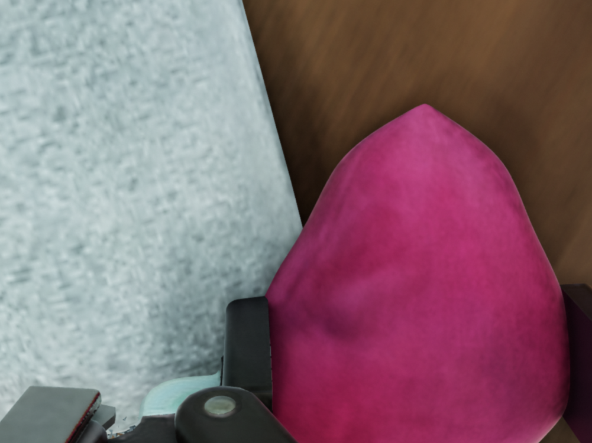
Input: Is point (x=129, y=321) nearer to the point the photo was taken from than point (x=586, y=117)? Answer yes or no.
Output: Yes
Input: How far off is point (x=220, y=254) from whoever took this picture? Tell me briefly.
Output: It's 152 mm away.
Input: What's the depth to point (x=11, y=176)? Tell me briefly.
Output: 142 mm from the camera.
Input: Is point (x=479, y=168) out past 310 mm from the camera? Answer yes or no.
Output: No
